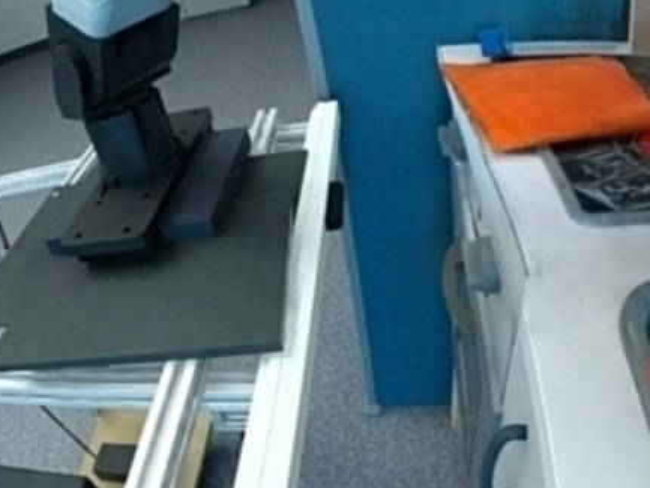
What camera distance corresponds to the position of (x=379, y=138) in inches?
25.14

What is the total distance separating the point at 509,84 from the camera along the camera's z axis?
1.377ft

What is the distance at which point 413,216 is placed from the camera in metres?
0.703

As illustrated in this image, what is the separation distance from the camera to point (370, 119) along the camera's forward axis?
62.4cm

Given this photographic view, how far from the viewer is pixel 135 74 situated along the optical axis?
34.8cm

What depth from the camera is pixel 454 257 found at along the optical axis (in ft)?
1.774

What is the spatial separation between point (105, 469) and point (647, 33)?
3.103ft

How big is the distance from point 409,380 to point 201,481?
1.318 feet

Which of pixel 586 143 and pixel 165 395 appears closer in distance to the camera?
pixel 165 395

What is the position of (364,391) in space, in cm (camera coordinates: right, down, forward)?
(7.5, 27.1, 100.6)

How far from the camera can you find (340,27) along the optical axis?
55.8 cm

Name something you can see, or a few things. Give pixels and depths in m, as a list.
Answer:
- orange cloth (524, 117): 0.377 m

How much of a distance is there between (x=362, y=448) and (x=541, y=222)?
2.316 feet

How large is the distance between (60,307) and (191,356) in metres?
0.116

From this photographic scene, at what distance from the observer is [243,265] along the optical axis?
1.137 ft

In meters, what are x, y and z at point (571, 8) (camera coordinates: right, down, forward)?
(0.262, -0.251, 0.517)

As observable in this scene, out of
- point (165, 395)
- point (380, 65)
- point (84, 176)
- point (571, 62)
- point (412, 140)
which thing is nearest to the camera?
point (165, 395)

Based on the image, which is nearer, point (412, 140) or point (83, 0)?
point (83, 0)
